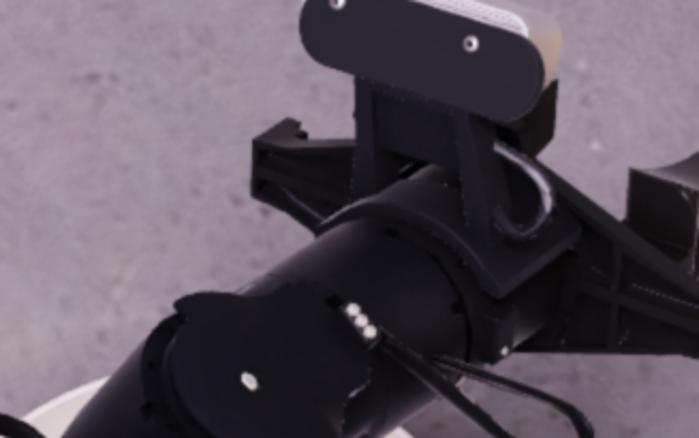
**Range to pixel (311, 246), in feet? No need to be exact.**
4 ft

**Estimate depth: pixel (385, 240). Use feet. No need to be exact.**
4 ft

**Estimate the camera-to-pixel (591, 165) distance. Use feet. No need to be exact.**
5 ft

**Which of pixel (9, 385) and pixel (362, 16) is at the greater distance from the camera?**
pixel (9, 385)

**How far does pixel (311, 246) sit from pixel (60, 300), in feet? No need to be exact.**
1 ft

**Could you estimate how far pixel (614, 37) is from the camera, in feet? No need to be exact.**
6 ft

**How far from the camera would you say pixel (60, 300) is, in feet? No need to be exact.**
5 ft

